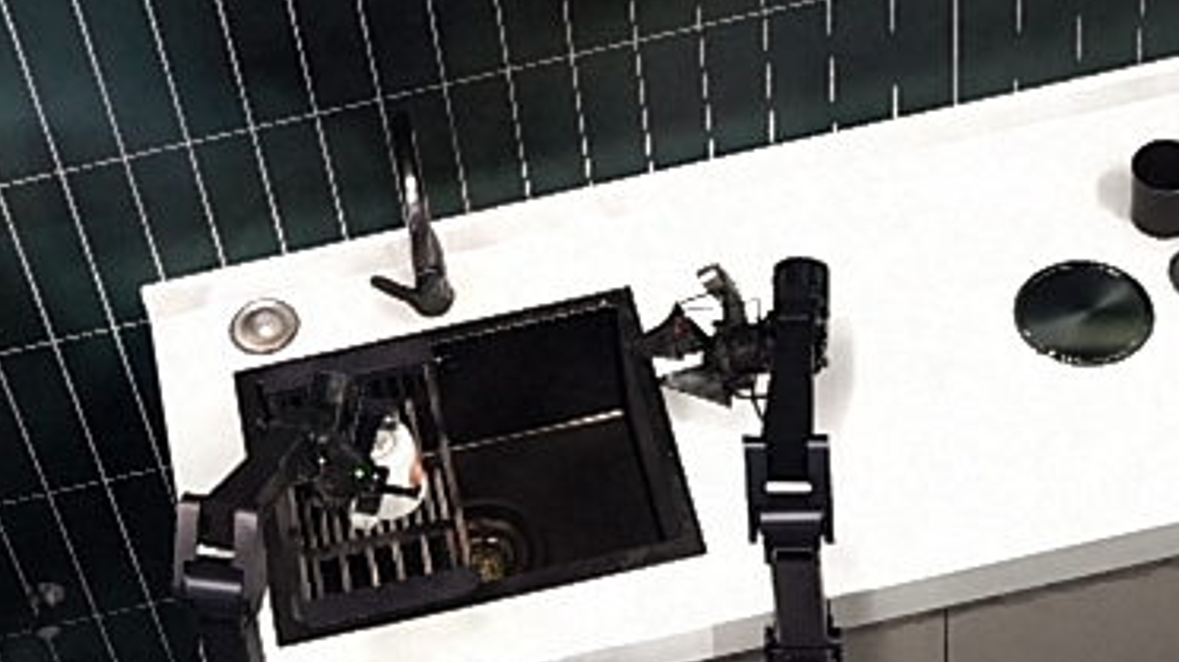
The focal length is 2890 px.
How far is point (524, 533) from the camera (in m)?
3.577
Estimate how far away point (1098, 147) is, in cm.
358.0
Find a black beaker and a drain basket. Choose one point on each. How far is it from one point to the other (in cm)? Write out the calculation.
Black beaker: at (1158, 207), depth ≈ 342.5 cm
Drain basket: at (461, 578), depth ≈ 328.0 cm
Difference in the image plane ≈ 93.0 cm
Depth difference = 342.5 - 328.0 = 14.5 cm
Straight-line distance = √(difference in the image plane² + depth difference²) = √(93.0² + 14.5²) = 94.1 cm
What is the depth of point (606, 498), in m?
3.589
